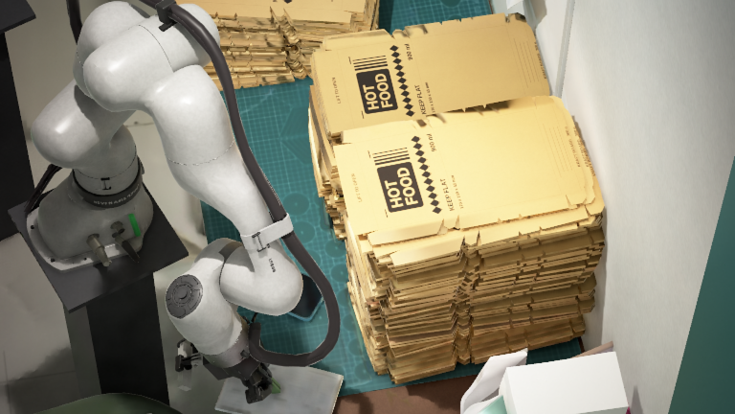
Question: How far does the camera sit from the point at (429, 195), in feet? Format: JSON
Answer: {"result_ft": 11.9}

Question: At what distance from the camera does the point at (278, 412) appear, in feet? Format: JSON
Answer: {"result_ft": 12.6}

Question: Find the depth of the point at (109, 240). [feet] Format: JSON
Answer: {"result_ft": 13.2}

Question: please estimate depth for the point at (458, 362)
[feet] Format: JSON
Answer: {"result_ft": 12.9}

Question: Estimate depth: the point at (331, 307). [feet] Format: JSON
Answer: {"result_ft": 12.0}

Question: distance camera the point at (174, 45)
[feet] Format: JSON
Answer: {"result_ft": 11.4}

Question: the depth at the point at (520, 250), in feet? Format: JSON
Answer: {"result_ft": 12.0}

